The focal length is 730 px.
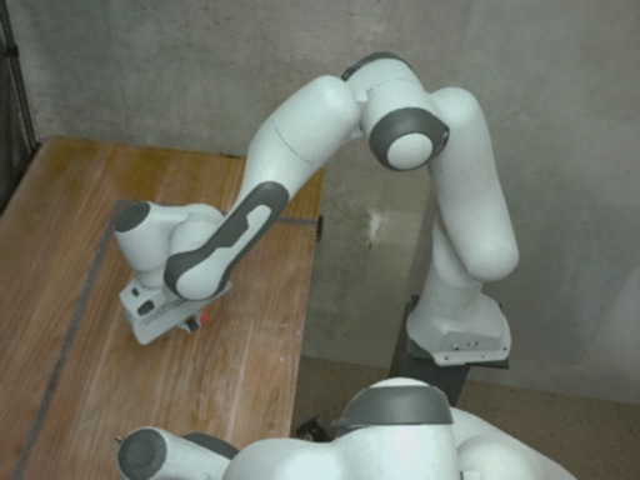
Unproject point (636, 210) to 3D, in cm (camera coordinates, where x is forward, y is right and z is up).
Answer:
(190.9, 83.4, 7.7)

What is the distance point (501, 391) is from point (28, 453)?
65.58 inches

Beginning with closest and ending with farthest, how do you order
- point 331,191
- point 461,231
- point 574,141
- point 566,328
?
point 461,231, point 574,141, point 331,191, point 566,328

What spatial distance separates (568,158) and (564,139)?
0.199 ft

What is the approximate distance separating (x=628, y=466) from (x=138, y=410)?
1.697 meters

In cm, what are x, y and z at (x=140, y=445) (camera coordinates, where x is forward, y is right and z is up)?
(96.7, -23.9, -27.4)

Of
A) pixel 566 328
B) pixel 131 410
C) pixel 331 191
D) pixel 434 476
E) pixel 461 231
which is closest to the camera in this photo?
pixel 434 476

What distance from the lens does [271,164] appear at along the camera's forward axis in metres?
1.082

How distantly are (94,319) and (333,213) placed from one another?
2.518 feet

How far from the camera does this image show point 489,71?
5.493ft

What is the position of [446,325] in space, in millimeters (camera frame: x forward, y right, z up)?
(1468, 257, -173)

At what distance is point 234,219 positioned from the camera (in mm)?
1093

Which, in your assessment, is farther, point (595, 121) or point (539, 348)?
point (539, 348)

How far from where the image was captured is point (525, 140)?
1.796m

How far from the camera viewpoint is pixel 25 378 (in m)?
1.424

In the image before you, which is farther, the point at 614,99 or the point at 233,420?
the point at 614,99

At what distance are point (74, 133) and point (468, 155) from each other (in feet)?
4.009

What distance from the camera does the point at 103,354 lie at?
147.4cm

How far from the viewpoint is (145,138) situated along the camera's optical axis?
1939mm

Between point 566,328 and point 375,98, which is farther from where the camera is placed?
point 566,328

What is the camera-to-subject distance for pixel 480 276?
1261 millimetres

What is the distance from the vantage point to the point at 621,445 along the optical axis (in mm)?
2396

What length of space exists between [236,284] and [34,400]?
479 mm
